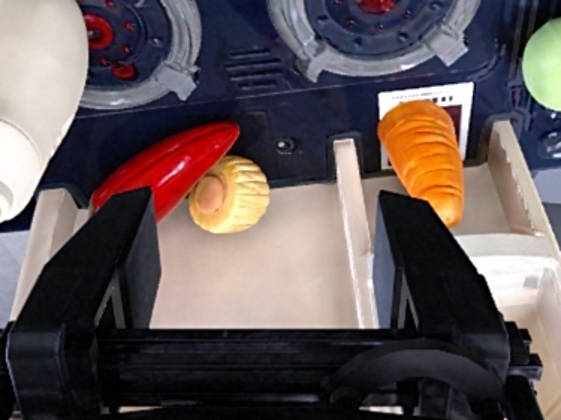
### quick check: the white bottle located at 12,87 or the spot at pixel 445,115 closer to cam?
The white bottle located at 12,87 is closer to the camera.

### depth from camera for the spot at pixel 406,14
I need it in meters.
I'd say 0.265 m.

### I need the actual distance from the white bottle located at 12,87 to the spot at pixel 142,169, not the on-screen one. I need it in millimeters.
Close to 105 mm.

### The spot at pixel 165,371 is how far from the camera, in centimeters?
12.5 cm.

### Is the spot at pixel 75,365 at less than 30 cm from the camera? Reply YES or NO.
YES.

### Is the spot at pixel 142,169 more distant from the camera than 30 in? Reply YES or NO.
NO.

